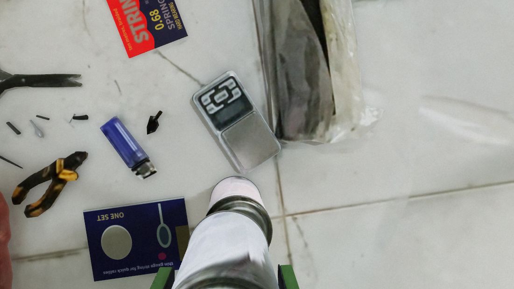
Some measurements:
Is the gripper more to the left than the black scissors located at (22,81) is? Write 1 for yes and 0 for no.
0
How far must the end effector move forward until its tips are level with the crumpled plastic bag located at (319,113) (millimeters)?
The crumpled plastic bag located at (319,113): 82 mm.
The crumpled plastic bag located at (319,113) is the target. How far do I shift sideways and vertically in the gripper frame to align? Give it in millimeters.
To center the crumpled plastic bag located at (319,113) on the tool axis, the gripper moves 102 mm to the right and 117 mm up.
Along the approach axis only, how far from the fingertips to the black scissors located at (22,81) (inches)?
4.1 in.
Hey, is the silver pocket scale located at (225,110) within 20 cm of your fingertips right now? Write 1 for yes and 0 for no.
1
